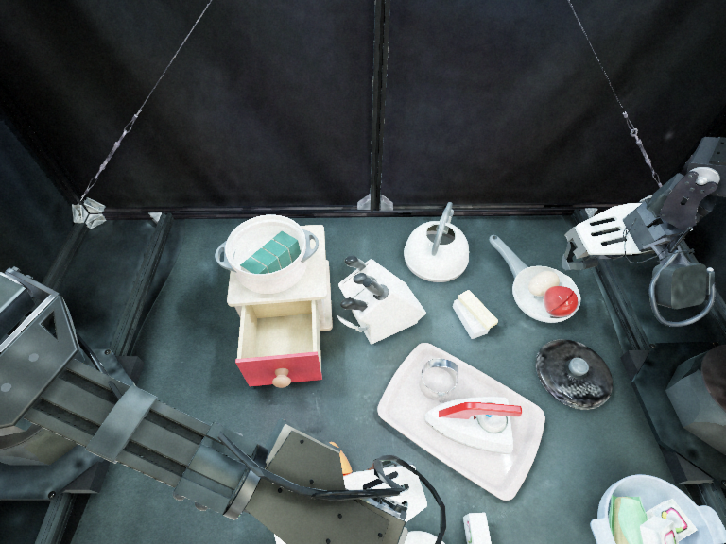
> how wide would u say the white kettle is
4.7 inches
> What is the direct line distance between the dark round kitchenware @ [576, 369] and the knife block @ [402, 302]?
11.3 inches
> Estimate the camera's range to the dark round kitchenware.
24.7 inches
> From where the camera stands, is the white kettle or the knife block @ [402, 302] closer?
The knife block
